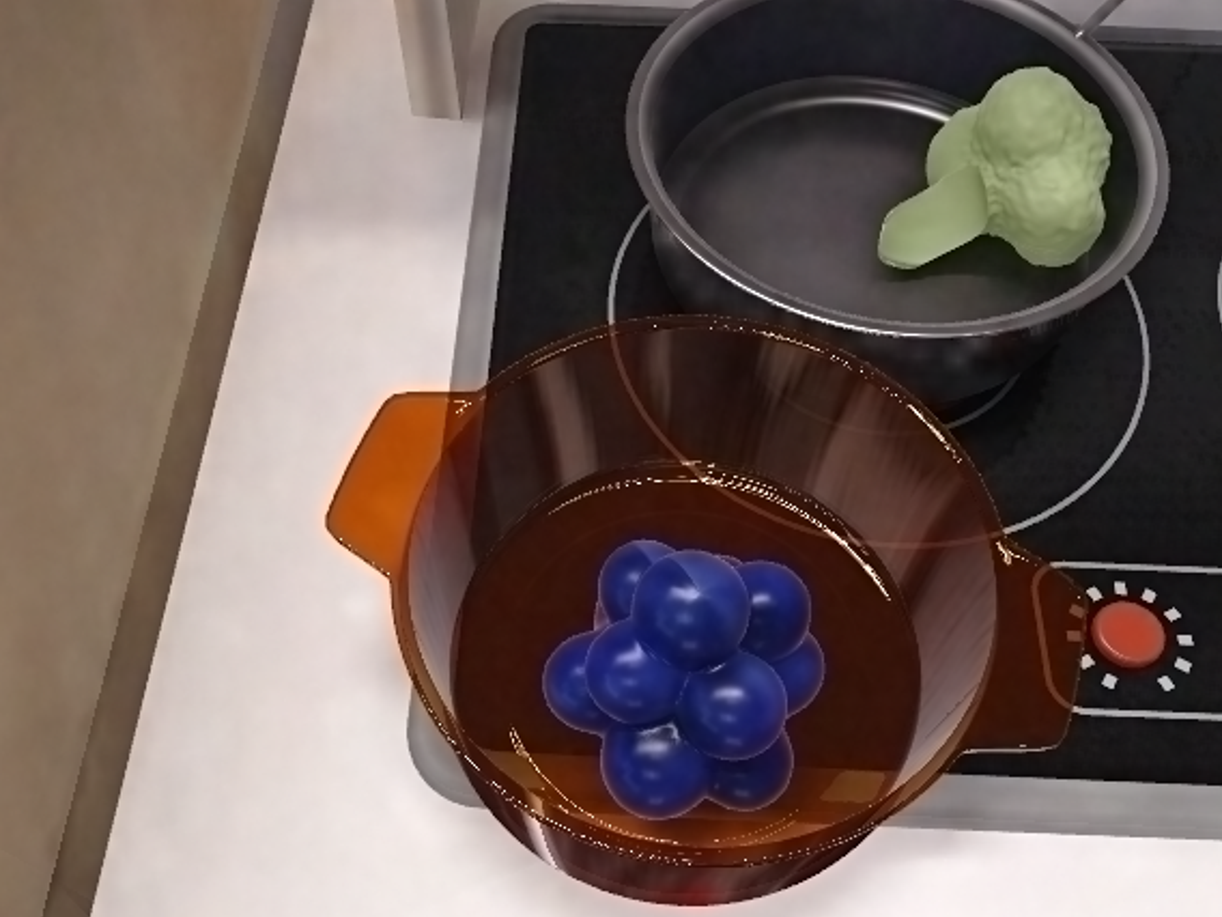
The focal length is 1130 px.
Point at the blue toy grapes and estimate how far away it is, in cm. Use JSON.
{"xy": [644, 672], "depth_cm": 16.0}
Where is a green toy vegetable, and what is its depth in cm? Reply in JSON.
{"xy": [977, 168], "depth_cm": 21.4}
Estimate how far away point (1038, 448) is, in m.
0.212
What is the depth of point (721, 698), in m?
0.158
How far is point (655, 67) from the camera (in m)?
0.213
